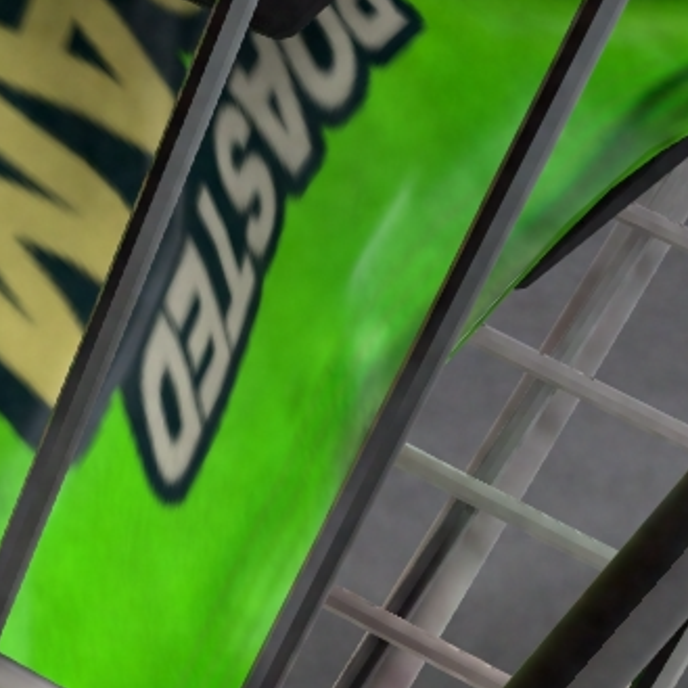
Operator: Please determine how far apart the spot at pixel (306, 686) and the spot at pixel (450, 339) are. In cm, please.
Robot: 56.6
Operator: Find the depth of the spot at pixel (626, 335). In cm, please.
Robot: 96.5
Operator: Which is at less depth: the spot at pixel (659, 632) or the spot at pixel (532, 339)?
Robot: spot at pixel (659, 632)
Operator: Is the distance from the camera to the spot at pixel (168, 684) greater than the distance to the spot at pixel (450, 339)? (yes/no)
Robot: yes
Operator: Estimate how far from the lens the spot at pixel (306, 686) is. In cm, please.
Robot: 92.1
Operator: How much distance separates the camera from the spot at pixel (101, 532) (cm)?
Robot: 47.2
